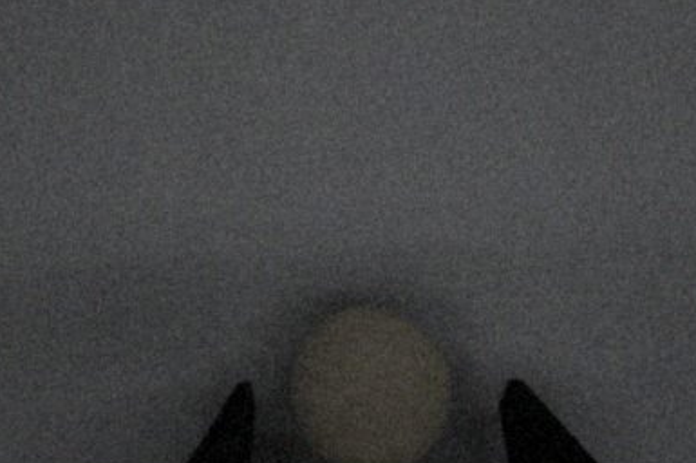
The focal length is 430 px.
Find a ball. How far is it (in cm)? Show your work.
Position in the image: (349, 409)
Opposite edges: (291, 390), (449, 390)
Size in pixels = 449 - 291 = 158 px
Physical size ≈ 3.7 cm
Depth = focal length * physical size / size in pixels = 430 * 3.7 / 158 = 10.1 cm
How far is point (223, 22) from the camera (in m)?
0.156
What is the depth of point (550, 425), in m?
0.097
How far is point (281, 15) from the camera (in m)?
0.157
